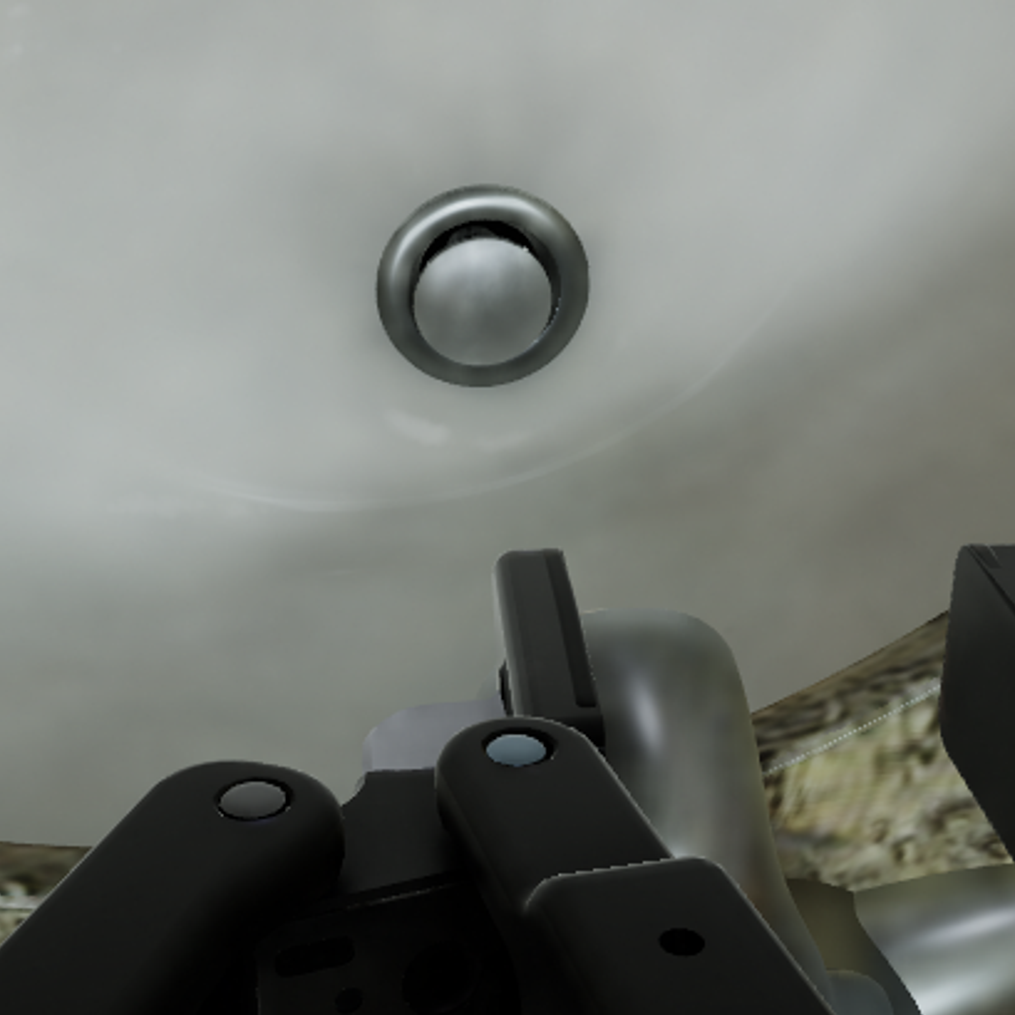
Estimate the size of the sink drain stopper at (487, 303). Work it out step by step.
Physical size ≈ 3.6 cm
Edge pixels: (422, 270), (543, 331)
Size in pixels = sqrt((543 - 422)^2 + (331 - 270)^2) = 136 px
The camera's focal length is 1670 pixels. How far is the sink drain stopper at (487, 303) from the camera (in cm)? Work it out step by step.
Depth = focal length * physical size / size in pixels = 1670 * 3.6 / 136 = 44.2 cm
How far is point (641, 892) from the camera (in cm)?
9.4
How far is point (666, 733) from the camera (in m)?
0.23
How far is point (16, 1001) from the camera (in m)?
0.09
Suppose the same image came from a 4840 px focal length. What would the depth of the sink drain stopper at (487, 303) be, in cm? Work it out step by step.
Depth = focal length * physical size / size in pixels = 4840 * 3.6 / 136 = 128.1 cm
